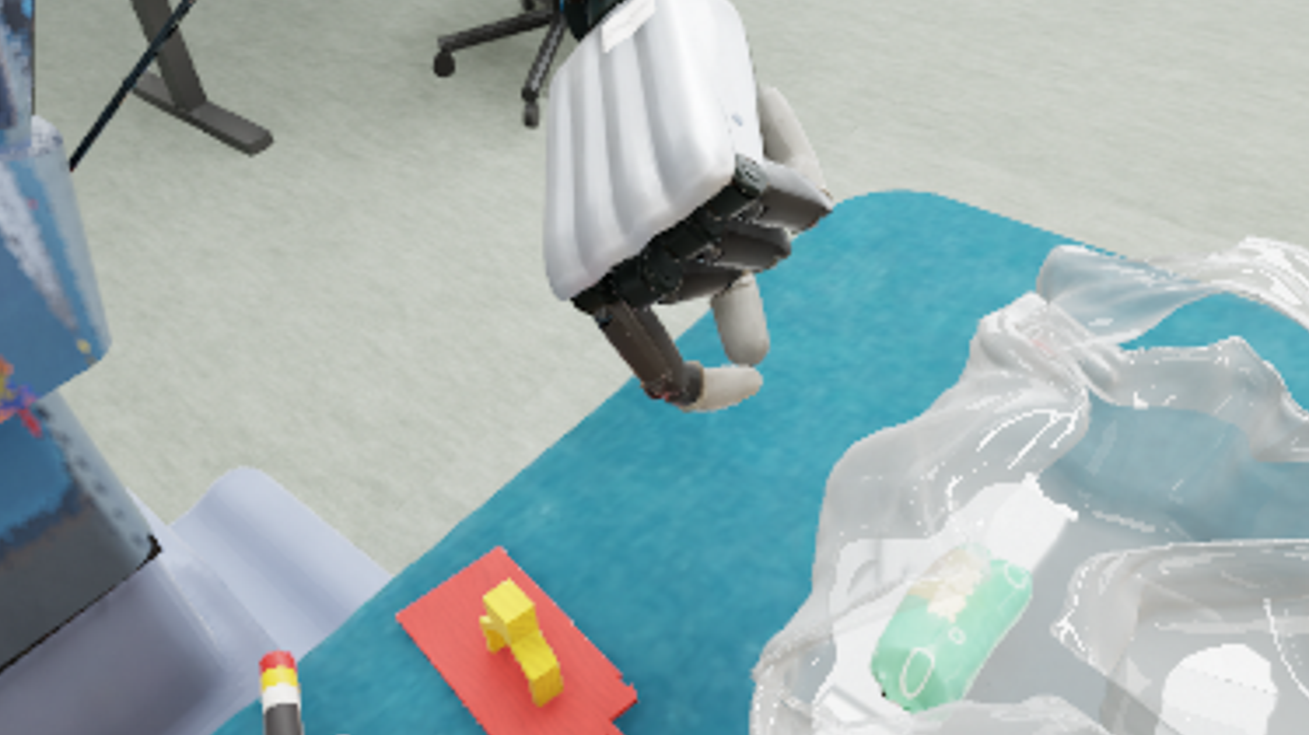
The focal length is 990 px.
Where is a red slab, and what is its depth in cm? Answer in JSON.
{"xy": [530, 642], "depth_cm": 48.2}
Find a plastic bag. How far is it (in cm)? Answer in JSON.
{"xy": [1223, 649], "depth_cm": 40.8}
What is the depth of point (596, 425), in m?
0.63
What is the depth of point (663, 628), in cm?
52.8
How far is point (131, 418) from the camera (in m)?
1.82
